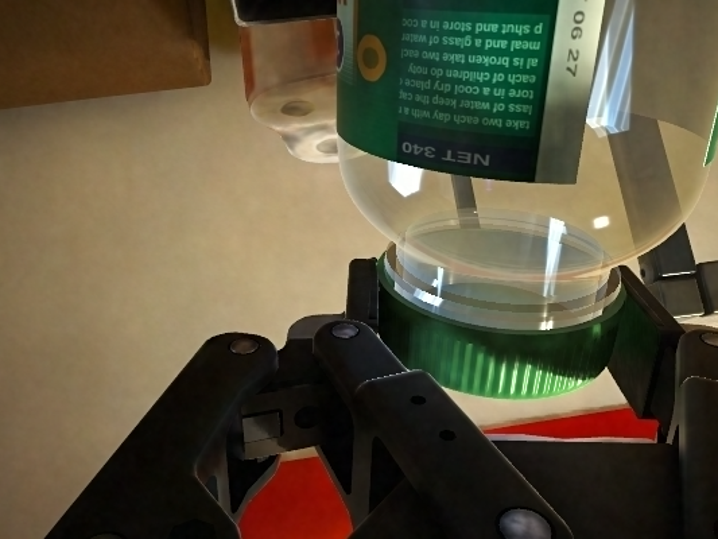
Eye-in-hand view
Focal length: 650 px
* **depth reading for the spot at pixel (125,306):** 1024 mm
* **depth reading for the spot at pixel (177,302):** 1024 mm
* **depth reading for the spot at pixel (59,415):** 985 mm
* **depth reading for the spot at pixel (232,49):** 1132 mm
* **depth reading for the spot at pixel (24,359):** 1007 mm
